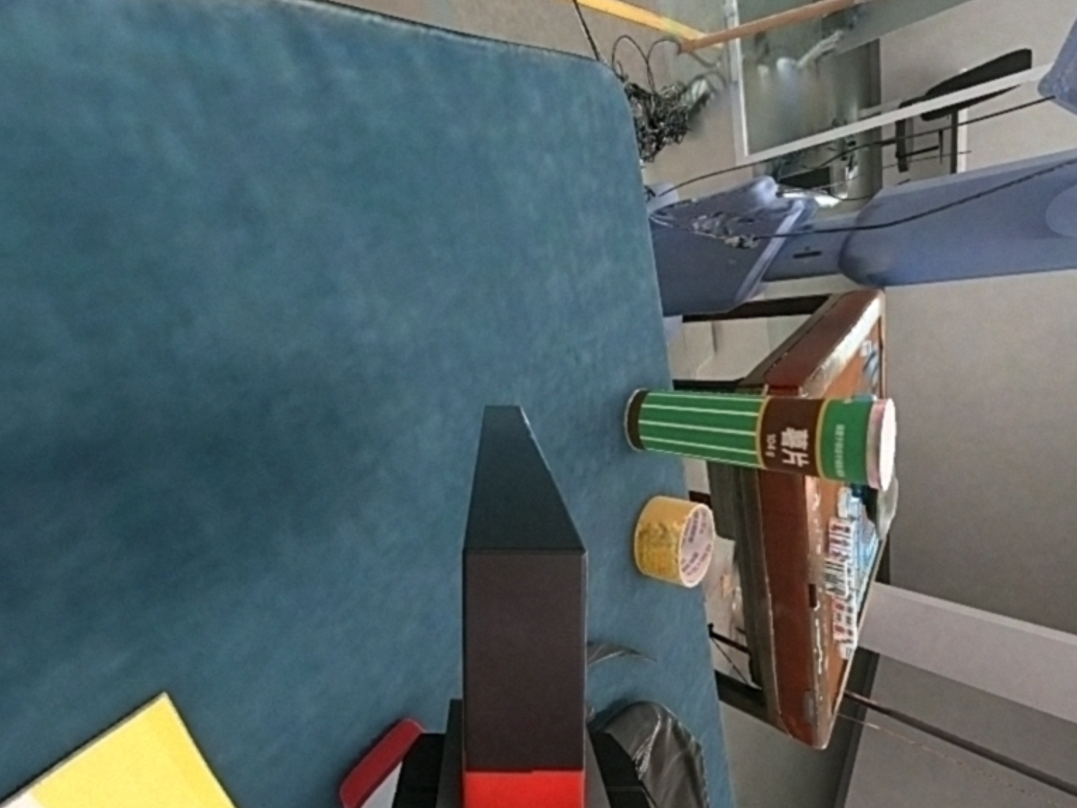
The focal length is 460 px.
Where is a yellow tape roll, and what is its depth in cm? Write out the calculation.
Location: (666, 525)
Edges: (666, 580), (682, 499)
Apparent size = sqrt((682 - 666)**2 + (580 - 499)**2) = 83 px
Real size ~ 8.6 cm
Distance = focal length * real size / apparent size = 460 * 8.6 / 83 = 47.7 cm
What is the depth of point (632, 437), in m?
0.475
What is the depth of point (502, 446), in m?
0.119
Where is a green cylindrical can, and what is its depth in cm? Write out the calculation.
Location: (719, 423)
Edges: (744, 466), (750, 394)
Apparent size = sqrt((750 - 744)**2 + (466 - 394)**2) = 72 px
Real size ~ 6.3 cm
Distance = focal length * real size / apparent size = 460 * 6.3 / 72 = 40.2 cm
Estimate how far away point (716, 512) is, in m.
1.480
